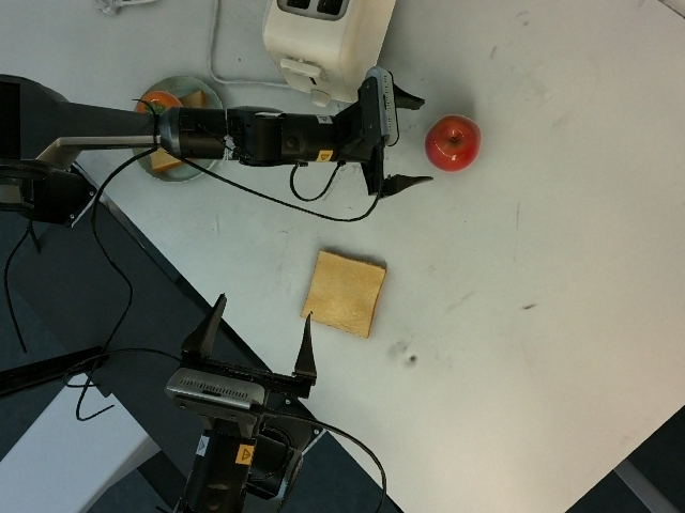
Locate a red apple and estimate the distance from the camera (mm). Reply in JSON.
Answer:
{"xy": [463, 139], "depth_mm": 563}

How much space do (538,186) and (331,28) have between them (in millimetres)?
368

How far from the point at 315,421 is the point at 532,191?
18.12 inches

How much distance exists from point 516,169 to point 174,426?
0.71m

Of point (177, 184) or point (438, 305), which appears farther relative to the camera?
point (177, 184)

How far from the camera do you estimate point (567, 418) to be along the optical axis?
60.0 centimetres

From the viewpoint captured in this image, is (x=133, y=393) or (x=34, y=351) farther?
(x=34, y=351)

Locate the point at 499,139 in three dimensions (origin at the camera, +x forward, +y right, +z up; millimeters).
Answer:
(623, 237, 177)

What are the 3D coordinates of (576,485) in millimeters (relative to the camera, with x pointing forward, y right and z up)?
(597, 339, -333)

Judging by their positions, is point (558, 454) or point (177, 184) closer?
point (558, 454)

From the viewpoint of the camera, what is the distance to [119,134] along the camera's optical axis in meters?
0.43

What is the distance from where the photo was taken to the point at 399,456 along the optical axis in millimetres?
648

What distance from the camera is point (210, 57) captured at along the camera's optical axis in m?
0.71

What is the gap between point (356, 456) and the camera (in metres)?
0.66

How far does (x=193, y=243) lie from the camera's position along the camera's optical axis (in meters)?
0.72

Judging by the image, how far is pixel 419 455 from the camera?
2.105 ft

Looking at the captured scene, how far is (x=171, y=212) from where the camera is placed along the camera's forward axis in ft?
2.40

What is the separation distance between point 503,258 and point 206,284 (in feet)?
1.61

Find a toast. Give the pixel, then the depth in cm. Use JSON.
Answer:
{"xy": [332, 291], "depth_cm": 65.6}
